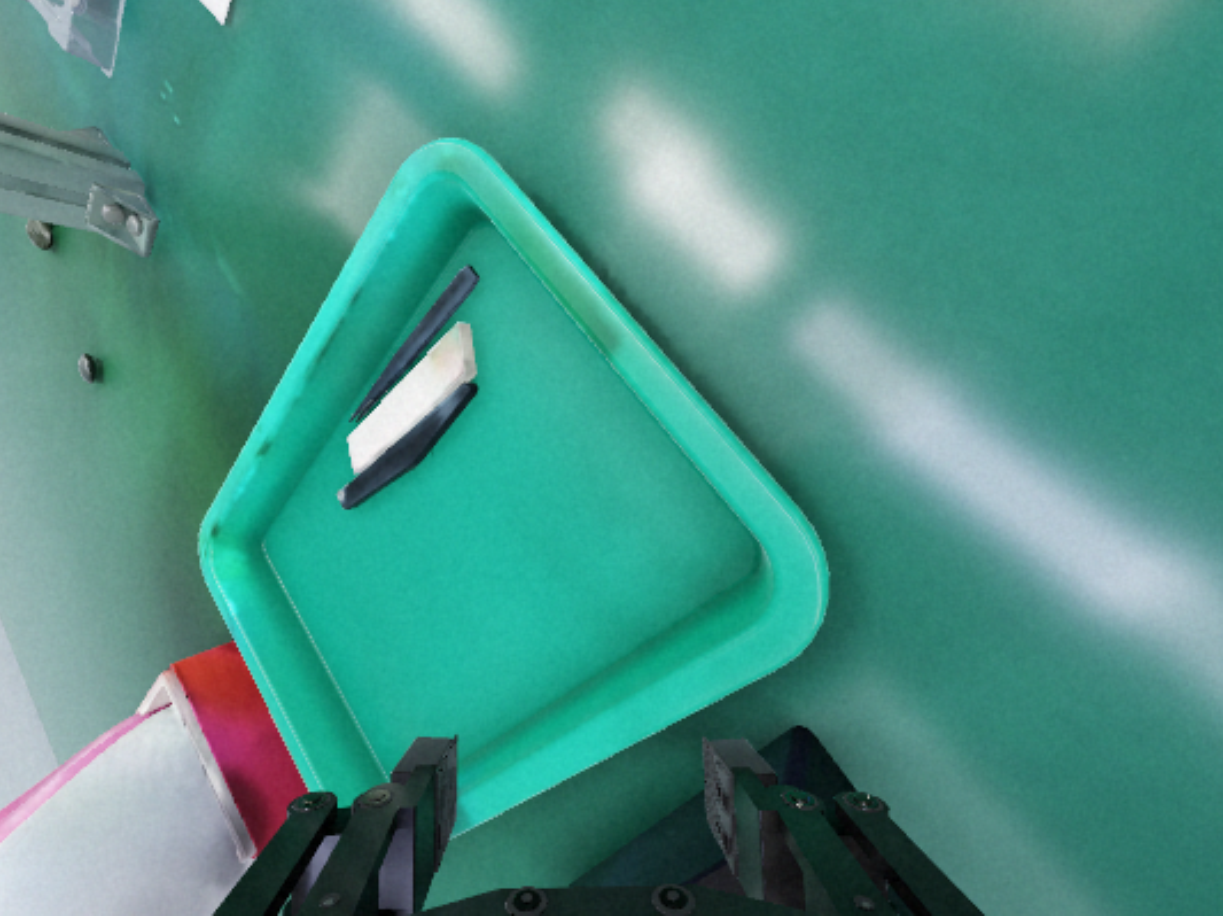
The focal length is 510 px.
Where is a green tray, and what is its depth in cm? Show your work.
Pixel: (496, 572)
Opposite edges: (296, 353), (635, 741)
Apparent size = sqrt((635 - 296)**2 + (741 - 353)**2) = 515 px
Real size ~ 20.3 cm
Depth = focal length * real size / apparent size = 510 * 20.3 / 515 = 20.1 cm
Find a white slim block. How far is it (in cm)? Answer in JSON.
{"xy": [441, 382], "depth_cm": 21.1}
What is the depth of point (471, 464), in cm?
21.7
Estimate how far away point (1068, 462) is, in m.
0.124
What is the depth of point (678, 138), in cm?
16.2
